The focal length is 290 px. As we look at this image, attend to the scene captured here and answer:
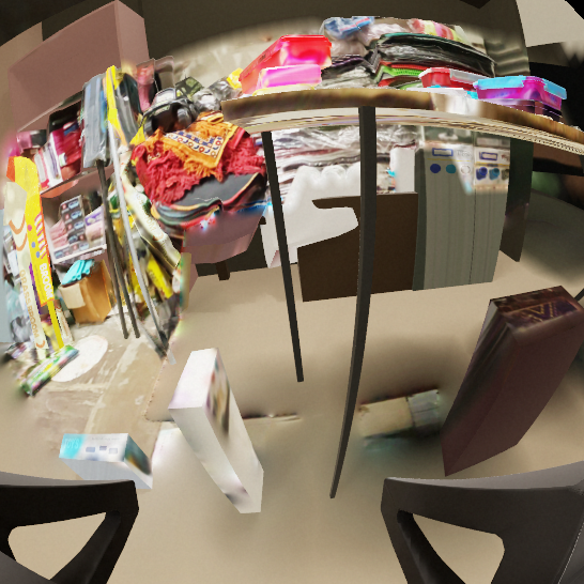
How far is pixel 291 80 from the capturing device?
0.950ft

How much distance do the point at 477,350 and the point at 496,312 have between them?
0.115 m

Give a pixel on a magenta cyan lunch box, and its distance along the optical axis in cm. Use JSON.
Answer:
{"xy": [522, 91], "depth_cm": 32.4}

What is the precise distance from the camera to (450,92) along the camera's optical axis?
7.63 inches

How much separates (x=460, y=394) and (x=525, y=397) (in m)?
0.173

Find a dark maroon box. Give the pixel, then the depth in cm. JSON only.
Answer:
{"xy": [529, 365], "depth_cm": 38.0}

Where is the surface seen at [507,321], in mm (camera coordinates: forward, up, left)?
(409, -47, -378)

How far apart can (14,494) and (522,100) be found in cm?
68.4

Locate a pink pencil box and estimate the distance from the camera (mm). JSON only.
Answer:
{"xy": [272, 75], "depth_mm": 284}

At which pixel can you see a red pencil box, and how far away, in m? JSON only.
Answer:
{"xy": [294, 47], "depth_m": 0.268}

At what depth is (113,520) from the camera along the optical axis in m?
0.060

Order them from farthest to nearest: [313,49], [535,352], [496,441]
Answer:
[496,441]
[535,352]
[313,49]

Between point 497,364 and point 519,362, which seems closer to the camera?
point 519,362

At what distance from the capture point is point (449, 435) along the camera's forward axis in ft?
2.000

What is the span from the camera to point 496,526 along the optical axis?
3.1 cm

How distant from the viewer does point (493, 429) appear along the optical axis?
47.8 cm

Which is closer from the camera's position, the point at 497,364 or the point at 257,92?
the point at 257,92

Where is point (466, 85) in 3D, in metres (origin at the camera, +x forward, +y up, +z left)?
(0.475, 0.487, -0.419)

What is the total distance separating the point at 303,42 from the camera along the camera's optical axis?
0.867ft

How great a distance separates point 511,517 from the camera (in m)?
0.029

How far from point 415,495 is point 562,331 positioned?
54.1 cm
